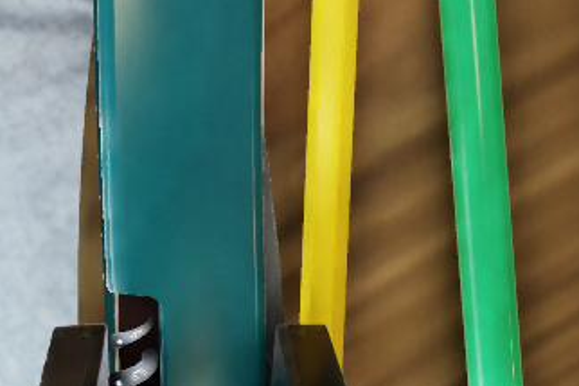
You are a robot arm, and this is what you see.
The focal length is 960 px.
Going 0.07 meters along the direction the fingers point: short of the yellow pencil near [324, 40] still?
no
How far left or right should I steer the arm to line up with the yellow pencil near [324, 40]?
right by 0.021 meters
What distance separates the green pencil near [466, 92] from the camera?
0.150 meters
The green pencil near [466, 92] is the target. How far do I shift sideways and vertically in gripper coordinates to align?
right by 0.044 meters and up by 0.032 meters
